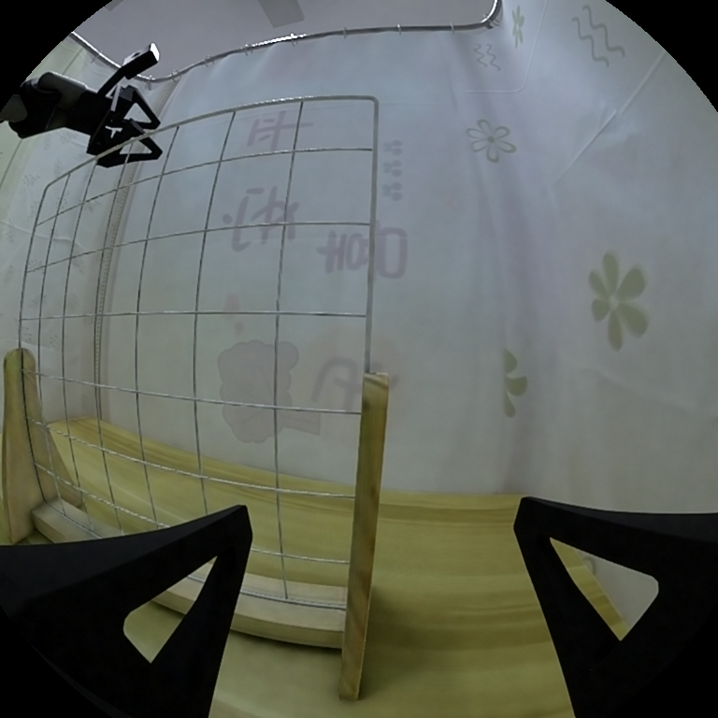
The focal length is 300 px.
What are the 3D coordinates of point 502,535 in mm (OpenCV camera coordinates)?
(171, 210, 287)

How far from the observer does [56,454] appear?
0.208 m

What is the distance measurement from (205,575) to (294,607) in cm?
7.9

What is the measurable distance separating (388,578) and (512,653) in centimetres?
13.7

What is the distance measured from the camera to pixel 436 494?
1.340ft

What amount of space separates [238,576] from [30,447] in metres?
0.339

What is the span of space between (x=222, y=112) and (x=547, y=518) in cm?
28.0

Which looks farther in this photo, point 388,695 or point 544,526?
point 388,695

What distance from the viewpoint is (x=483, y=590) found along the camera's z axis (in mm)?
200

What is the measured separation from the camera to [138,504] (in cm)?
28.2

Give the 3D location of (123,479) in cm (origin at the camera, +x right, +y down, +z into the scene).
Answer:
(-35.6, 18.2, 33.0)

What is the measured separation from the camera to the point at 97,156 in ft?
0.496

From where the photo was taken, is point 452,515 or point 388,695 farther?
point 452,515

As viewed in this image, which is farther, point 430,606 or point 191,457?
point 191,457

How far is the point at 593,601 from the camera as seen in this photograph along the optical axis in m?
0.146

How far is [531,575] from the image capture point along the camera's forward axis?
0.066 metres

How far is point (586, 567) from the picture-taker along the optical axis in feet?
0.640
